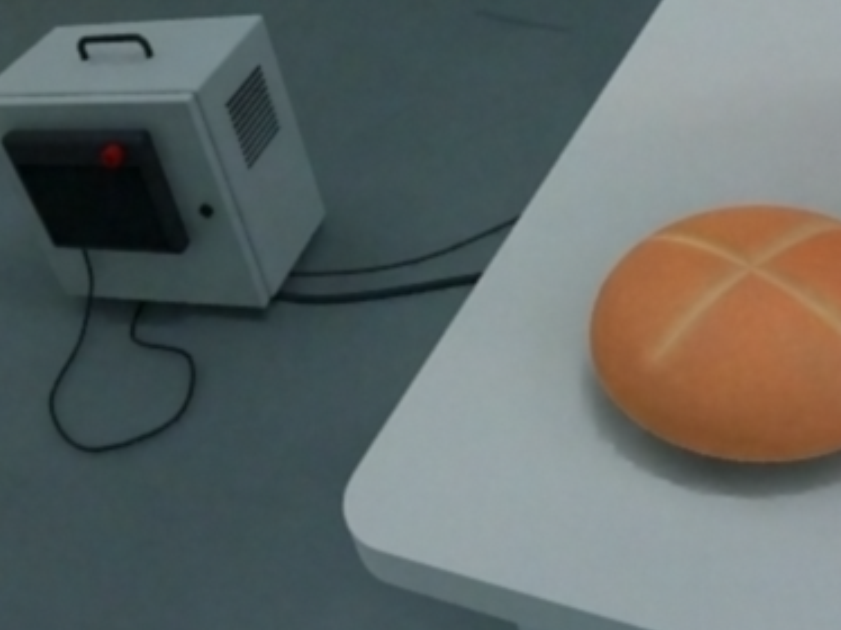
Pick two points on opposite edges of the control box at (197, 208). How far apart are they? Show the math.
Actual span ≈ 49.7 cm
Edge pixels: (44, 249), (314, 178)
Apparent span = √((314 - 44)² + (249 - 178)²) = 279 px
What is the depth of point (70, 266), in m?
1.91
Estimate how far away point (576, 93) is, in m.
2.19
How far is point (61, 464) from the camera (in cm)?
165.0
